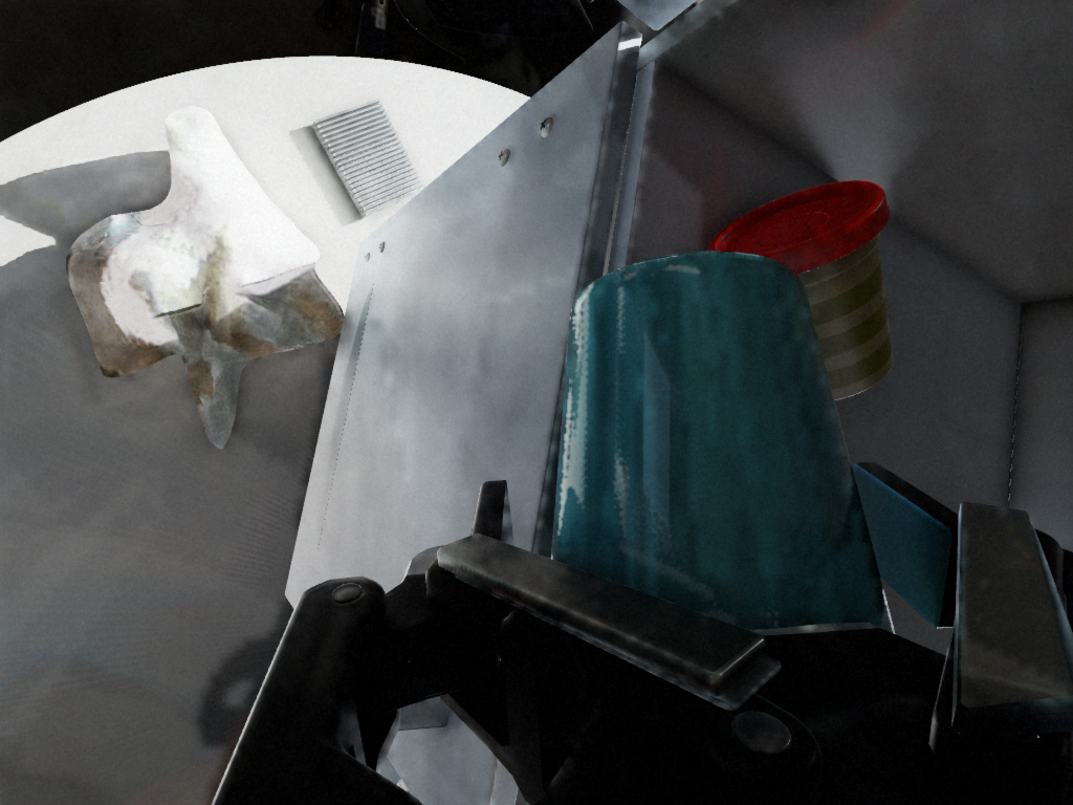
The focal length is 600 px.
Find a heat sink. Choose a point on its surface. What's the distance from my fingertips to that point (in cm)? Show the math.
Where the fingertips would meet: pixel (665, 485), depth: about 16.4 cm
Heat sink: pixel (359, 154), depth: about 48.8 cm
Forward = object depth - fingertip depth = 48.8 - 16.4 = 32.4 cm
Right of the fingertips: about -18.0 cm
Down from the fingertips: about -22.5 cm
Straight-line distance = sqrt(forward^2 + right^2 + down^2) = sqrt(32.4^2 + (-18.0)^2 + (-22.5)^2) = 43.4 cm
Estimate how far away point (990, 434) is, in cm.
30.4
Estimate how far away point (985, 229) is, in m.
0.254
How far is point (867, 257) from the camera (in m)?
0.167
